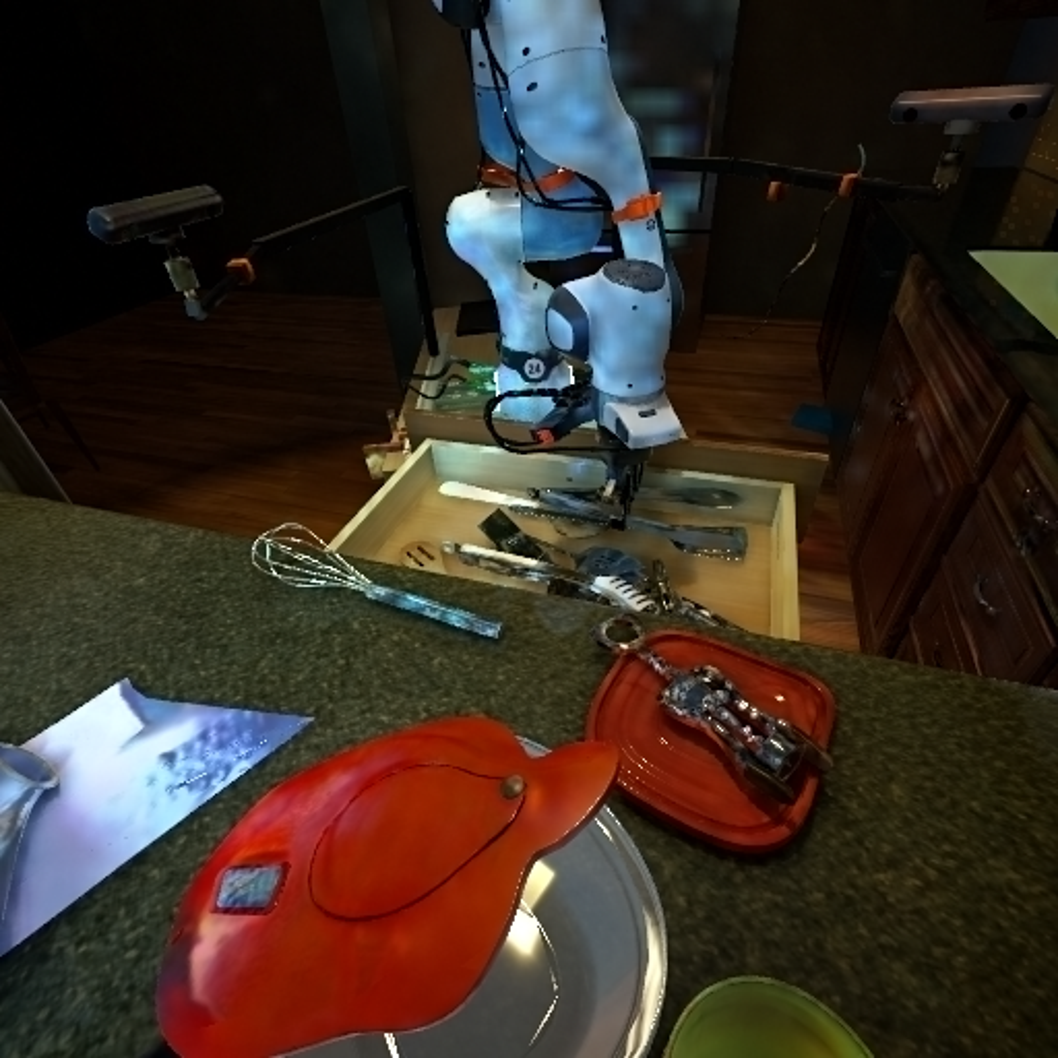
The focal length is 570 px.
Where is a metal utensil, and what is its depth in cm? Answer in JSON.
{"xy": [618, 567], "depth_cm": 78.5}
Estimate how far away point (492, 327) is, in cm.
164.7
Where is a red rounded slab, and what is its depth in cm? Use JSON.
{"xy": [416, 897], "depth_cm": 25.0}
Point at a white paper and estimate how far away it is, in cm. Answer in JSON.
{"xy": [77, 839], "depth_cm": 38.7}
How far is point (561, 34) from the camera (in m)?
0.567
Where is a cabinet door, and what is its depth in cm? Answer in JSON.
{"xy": [897, 387], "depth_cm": 152.2}
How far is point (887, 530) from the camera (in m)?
1.406
